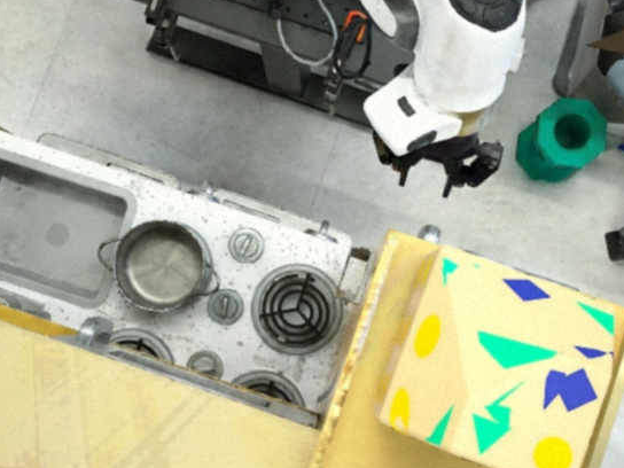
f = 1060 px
Guess how far the silver pot at pixel (168, 262) is from the lens. Give it in meters. A rough figure will do. Just the number.
1.6
need distance the surface at (223, 163) to the green faceted stand at pixel (564, 147)
Give it in meters. A rough figure will do. Just the number.
0.7
How far does the surface at (223, 163) lie from the point of view of this shot? Give it in meters. A rough figure will do. Just the number.
2.2
Depth check: which is nearer the camera, the surface at (340, 434) or the green faceted stand at pixel (564, 147)?
surface at (340, 434)
At what distance from the camera does the surface at (622, 387) appear? Give it in meters. A rough figure will do. Just the number.
1.1
What is the direct line distance between the silver pot at pixel (168, 262) and the surface at (622, 387)? Give it in meters. A rough figure will do. Just the number.
0.7
Give the 3D distance separating the surface at (340, 434) and the surface at (515, 85). Give it in meters. A rough figure will do. Just the number.
1.2
